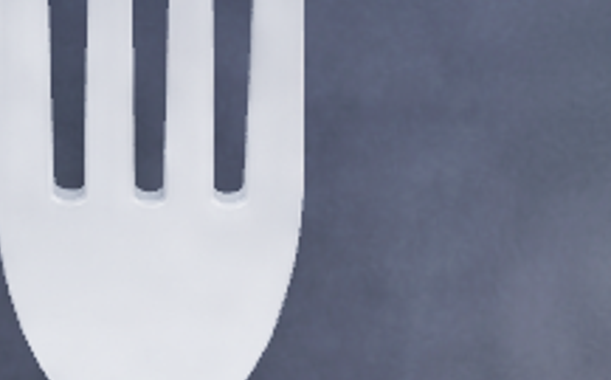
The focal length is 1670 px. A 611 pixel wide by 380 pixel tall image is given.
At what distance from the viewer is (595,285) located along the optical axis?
24.9cm

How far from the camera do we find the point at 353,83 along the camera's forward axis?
0.245m

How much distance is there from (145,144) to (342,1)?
36 millimetres

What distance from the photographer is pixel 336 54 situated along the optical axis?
245 mm

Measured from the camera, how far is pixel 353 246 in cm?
24.6

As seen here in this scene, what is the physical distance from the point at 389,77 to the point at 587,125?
0.030 m

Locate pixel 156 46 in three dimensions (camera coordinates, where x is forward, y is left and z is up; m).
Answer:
(0.242, 0.022, 0.021)

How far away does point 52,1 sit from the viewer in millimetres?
241

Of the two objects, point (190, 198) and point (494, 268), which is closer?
point (190, 198)

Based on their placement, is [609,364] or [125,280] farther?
[609,364]

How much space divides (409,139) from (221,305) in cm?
10.2

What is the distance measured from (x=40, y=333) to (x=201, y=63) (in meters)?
0.033

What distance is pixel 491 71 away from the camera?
9.72 inches

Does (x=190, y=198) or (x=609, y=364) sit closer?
(x=190, y=198)

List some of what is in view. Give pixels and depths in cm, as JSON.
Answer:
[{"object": "white fork", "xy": [206, 291], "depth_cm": 14.8}]

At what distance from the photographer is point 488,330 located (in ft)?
0.813

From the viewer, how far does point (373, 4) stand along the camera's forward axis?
0.804 ft

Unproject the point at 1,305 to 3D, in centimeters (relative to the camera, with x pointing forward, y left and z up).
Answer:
(24.1, 4.4, -1.7)
